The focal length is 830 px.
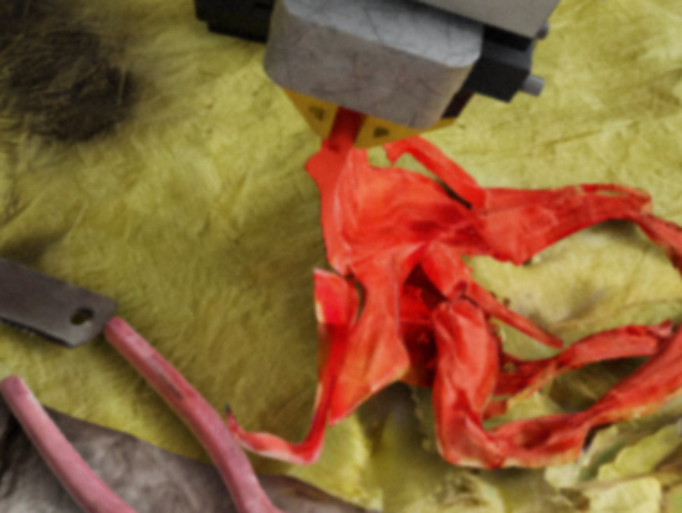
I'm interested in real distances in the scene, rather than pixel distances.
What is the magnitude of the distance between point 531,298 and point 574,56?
20.0cm

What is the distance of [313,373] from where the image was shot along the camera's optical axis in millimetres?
328

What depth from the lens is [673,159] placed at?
1.358ft

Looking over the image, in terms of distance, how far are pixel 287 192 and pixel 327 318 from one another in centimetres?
11.2

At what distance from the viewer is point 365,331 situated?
29.7 centimetres

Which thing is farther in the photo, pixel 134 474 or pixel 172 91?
pixel 172 91

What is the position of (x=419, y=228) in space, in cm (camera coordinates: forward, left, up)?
(34.7, -3.3, 1.2)

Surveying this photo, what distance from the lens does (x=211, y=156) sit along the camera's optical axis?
1.368 feet

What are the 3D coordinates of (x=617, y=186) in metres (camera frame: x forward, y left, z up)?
(0.392, -0.129, 0.033)

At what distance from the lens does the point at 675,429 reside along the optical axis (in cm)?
31.2

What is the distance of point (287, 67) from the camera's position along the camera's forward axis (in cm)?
17.0

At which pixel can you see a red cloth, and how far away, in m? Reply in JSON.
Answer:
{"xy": [394, 241], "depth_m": 0.337}

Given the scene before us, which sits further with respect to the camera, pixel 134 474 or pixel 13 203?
pixel 13 203

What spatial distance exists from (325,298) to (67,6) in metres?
0.330

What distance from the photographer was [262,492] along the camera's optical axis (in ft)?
0.965

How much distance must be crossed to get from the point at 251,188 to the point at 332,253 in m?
0.109

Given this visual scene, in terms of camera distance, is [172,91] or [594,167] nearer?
[594,167]

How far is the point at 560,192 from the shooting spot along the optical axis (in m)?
0.387
